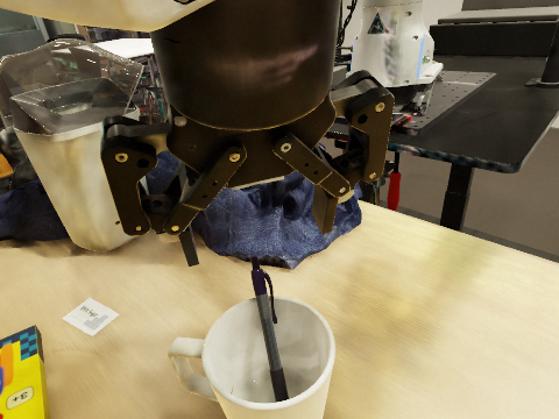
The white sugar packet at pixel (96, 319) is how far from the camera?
405 mm

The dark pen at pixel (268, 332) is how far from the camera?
286 mm

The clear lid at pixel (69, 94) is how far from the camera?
417 mm

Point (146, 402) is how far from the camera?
321 mm

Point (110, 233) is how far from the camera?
508 mm

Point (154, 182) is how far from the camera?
541 mm

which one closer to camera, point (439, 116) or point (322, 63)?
point (322, 63)

